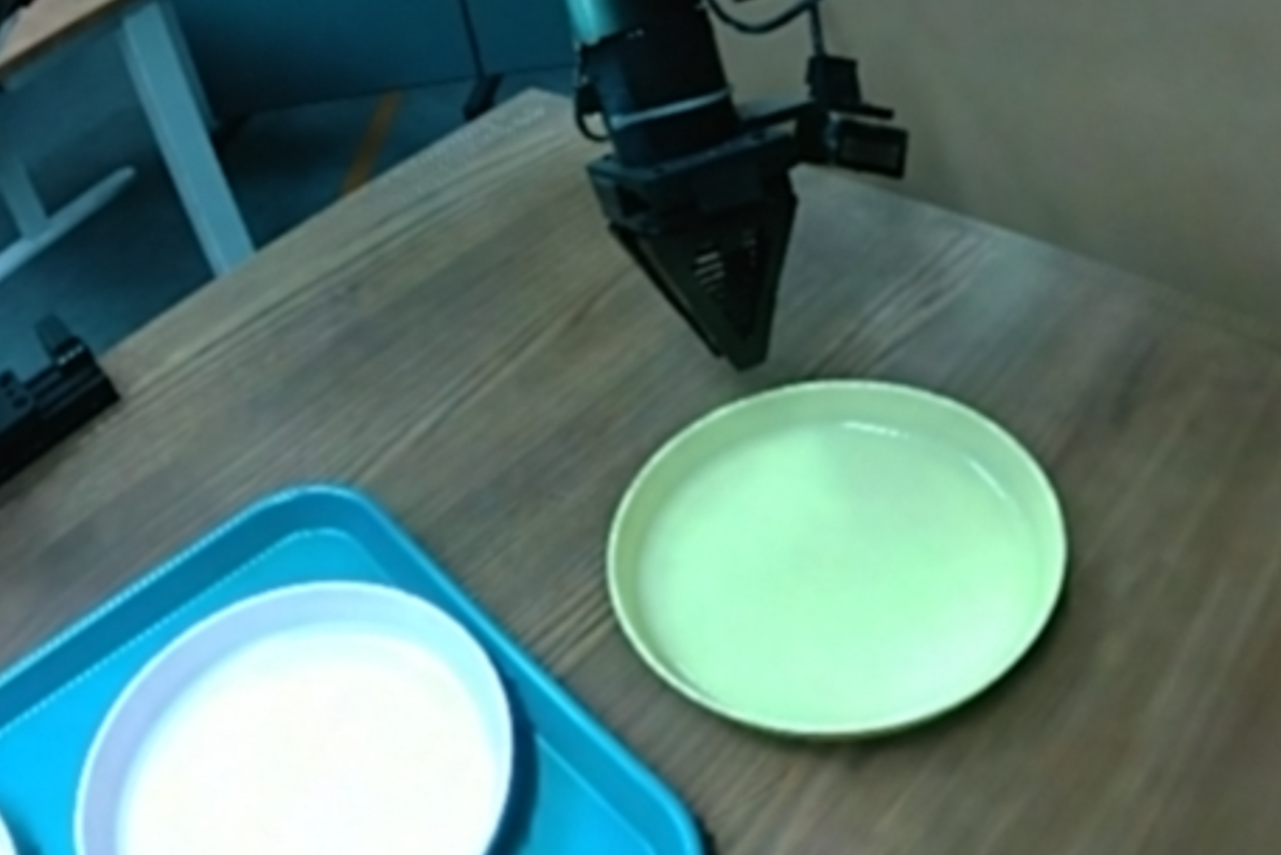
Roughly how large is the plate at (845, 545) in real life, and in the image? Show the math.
Physical size: about 18.5 cm
Edge pixels: (608, 560), (1065, 560)
Size in the image = 1065 - 608 = 457 px
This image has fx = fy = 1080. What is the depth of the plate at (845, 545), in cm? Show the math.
Distance from the camera = focal length * physical size / size in the image = 1080 * 18.5 / 457 = 43.7 cm
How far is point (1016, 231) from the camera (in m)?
0.611
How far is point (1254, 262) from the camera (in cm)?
50.8
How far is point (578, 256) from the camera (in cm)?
65.1
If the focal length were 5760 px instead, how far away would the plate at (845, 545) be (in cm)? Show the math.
Distance from the camera = focal length * physical size / size in the image = 5760 * 18.5 / 457 = 233.2 cm
